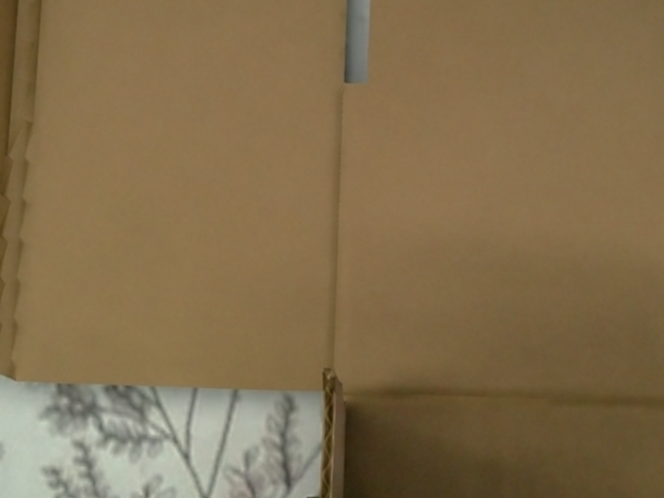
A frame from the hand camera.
In this image, the depth of the point at column 619, row 253 is roughly 17.8 centimetres.
In this image, the depth of the point at column 648, row 451 is roughly 17.1 centimetres.
In this image, the depth of the point at column 153, row 220 is roughly 18.0 centimetres.
In this image, the depth of the point at column 241, row 433 is roughly 18.1 centimetres.
In this image, the depth of the point at column 43, row 230 is roughly 18.0 centimetres.
In this image, the depth of the point at column 234, row 150 is roughly 18.2 centimetres.
